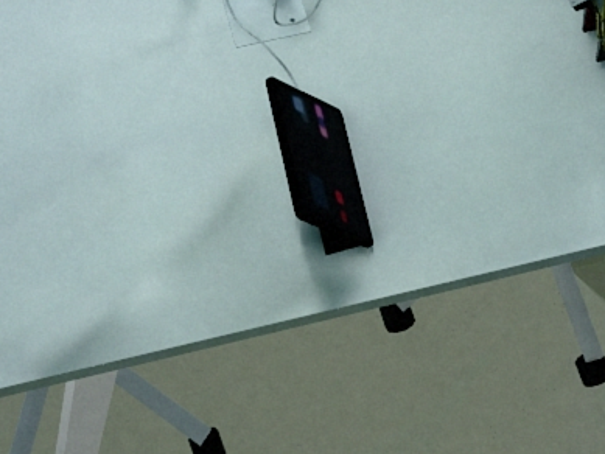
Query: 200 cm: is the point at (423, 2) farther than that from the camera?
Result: yep
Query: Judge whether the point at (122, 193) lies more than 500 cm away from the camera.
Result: nope
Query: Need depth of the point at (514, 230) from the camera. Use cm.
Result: around 301 cm
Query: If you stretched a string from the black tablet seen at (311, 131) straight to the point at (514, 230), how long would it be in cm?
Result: around 30 cm
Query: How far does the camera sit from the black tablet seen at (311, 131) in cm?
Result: around 303 cm
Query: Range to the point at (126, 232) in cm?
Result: around 304 cm
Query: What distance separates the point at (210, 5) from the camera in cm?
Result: around 323 cm
